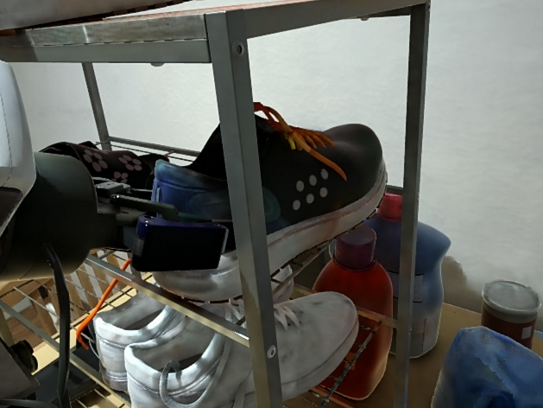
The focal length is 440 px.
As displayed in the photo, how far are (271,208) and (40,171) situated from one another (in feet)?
0.584

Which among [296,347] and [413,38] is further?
[296,347]

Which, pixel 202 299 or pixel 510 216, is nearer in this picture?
pixel 202 299

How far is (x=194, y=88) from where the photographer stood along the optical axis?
1.163 metres

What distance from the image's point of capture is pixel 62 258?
0.784ft

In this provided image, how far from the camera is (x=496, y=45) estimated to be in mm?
724

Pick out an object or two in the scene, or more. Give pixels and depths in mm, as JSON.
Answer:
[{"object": "metal shoe rack", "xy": [148, 37], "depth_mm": 243}, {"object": "white sneaker", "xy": [196, 404], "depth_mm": 429}]

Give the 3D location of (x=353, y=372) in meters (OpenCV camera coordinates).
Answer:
(0.133, 0.273, 0.730)

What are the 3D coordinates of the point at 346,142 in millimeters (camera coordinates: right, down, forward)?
(79, -66, 463)

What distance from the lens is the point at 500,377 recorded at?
602mm

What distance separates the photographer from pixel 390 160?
3.005 ft

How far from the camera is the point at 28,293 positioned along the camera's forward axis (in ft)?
3.372

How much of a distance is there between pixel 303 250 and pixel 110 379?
0.969 ft

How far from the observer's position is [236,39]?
0.701 ft

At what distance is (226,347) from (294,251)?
0.451 ft

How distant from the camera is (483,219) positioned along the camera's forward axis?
856mm

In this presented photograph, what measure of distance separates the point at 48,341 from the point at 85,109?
1.111 metres
